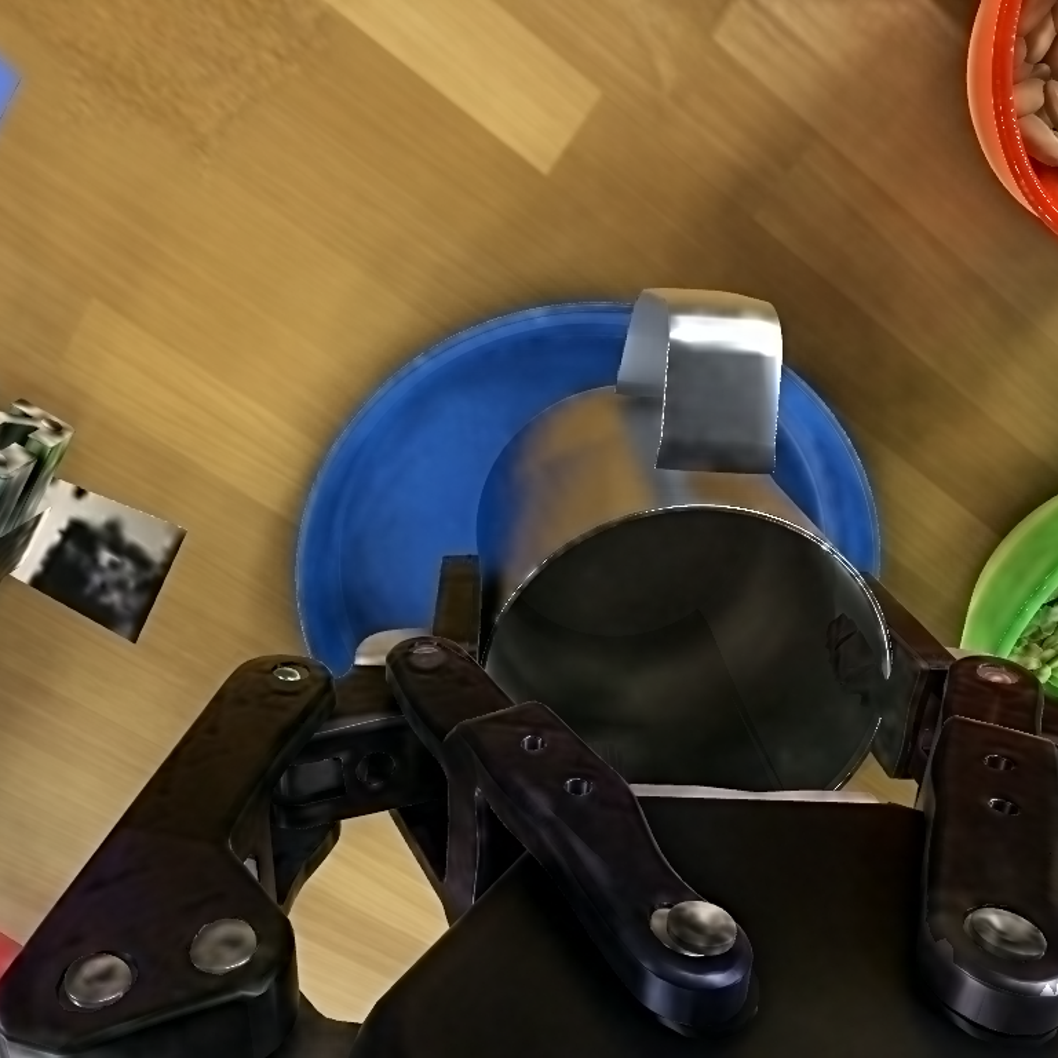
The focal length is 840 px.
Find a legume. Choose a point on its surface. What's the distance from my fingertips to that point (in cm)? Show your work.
Where the fingertips would meet: at (647, 592), depth ≈ 17.2 cm
Legume: at (1049, 154), depth ≈ 22.2 cm
Forward = object depth − fingertip depth = 22.2 − 17.2 = 5.0 cm
Right of the fingertips ≈ 11.5 cm
Down from the fingertips ≈ -11.2 cm
Straight-line distance = √(forward² + right² + down²) = √(5.0² + 11.5² + (-11.2)²) = 16.8 cm
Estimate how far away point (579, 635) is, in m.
0.22
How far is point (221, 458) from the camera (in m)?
0.27
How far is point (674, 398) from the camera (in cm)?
12.3
